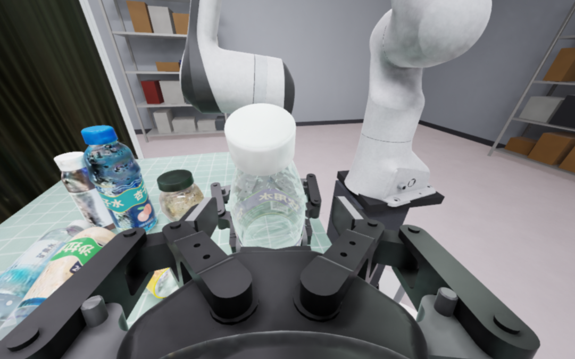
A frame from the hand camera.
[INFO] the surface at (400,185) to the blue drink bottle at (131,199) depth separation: 12.6 centimetres
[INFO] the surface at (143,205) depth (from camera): 37.0 centimetres
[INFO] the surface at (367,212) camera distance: 47.0 centimetres
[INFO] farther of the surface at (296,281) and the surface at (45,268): the surface at (45,268)
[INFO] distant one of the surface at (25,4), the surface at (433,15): the surface at (25,4)
